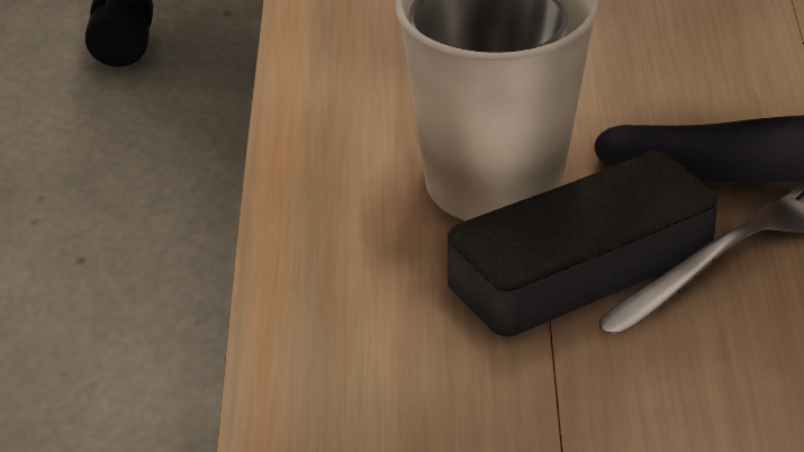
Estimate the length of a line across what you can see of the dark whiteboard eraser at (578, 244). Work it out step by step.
Real span: about 12.8 cm
Edges: (453, 292), (714, 193)
Span in the image = sqrt((714 - 453)^2 + (292 - 193)^2) = 279 px
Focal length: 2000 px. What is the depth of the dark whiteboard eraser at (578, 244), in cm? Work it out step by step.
Depth = focal length * real span / span in the image = 2000 * 12.8 / 279 = 91.8 cm
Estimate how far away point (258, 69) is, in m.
1.081
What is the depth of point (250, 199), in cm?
98.7
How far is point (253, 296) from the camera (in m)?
0.927
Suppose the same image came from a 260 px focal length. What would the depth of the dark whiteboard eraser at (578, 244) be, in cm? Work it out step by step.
Depth = focal length * real span / span in the image = 260 * 12.8 / 279 = 11.9 cm
